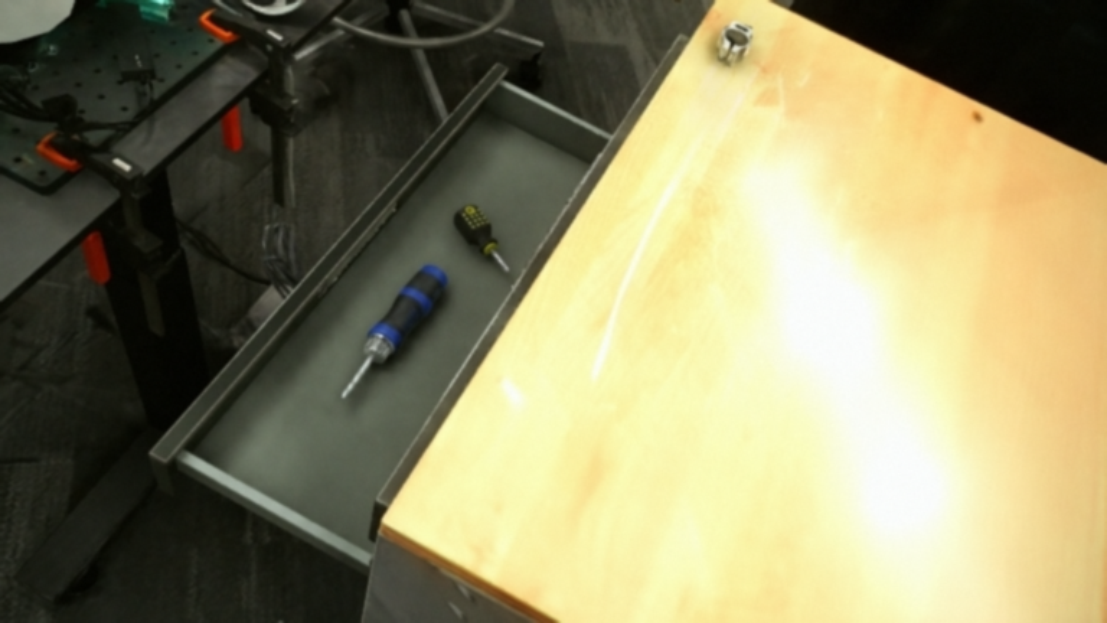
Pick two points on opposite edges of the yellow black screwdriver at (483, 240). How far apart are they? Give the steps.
Real size ≈ 9.4 cm
Edge pixels: (460, 209), (508, 272)
Size in pixels = √((508 − 460)² + (272 − 209)²) = 79 px
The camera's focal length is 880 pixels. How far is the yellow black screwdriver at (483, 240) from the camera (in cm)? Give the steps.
Distance from the camera = focal length × real size ÷ size in pixels = 880 × 9.4 ÷ 79 = 104.7 cm
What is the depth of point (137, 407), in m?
1.435
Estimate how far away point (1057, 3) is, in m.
1.792
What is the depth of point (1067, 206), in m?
0.856
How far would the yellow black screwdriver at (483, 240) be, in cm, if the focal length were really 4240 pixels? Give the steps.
Distance from the camera = focal length × real size ÷ size in pixels = 4240 × 9.4 ÷ 79 = 504.5 cm
